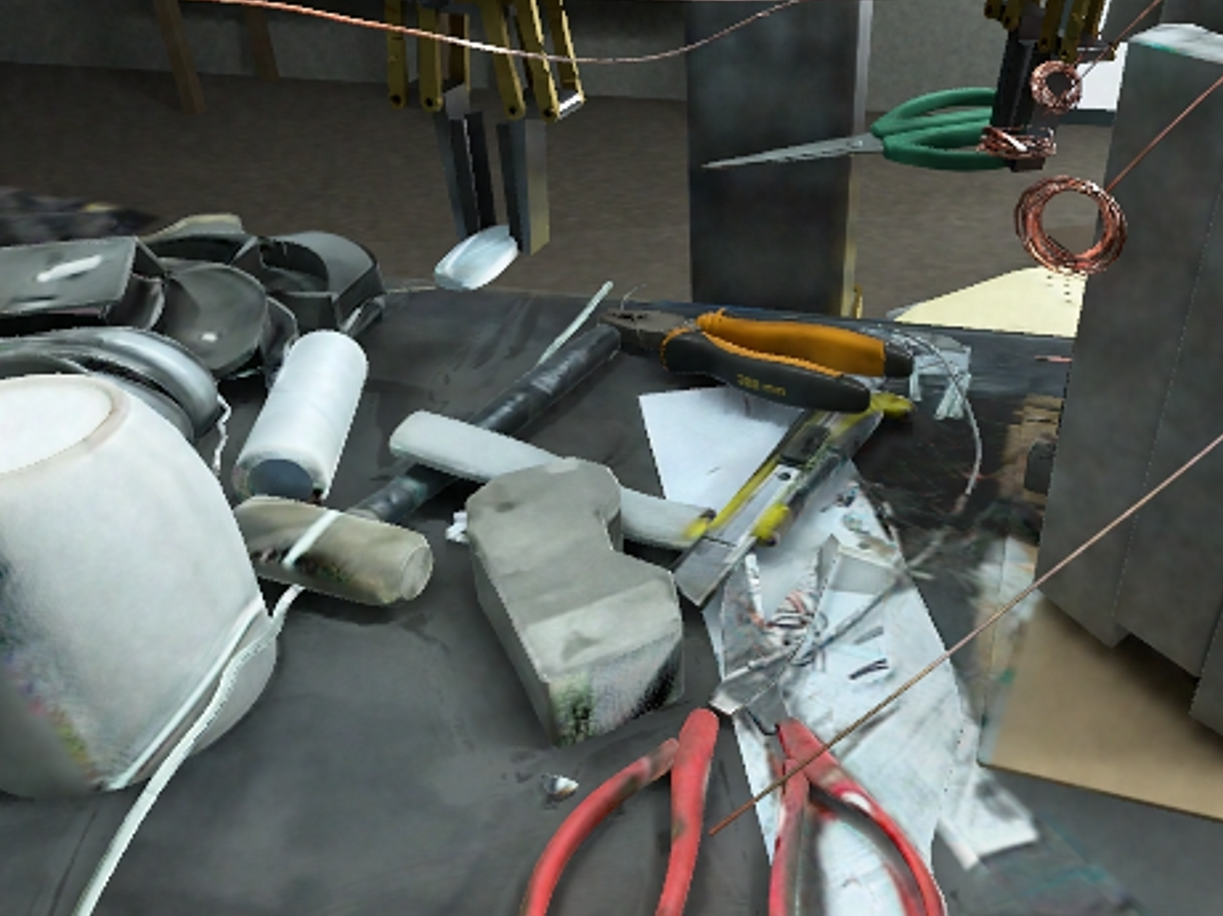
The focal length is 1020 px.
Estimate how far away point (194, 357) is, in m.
0.510
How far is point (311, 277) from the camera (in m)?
0.621
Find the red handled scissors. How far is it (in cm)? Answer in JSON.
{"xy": [701, 726], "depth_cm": 34.0}
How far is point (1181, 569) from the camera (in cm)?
33.0
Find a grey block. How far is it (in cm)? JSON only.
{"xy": [534, 574], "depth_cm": 37.0}
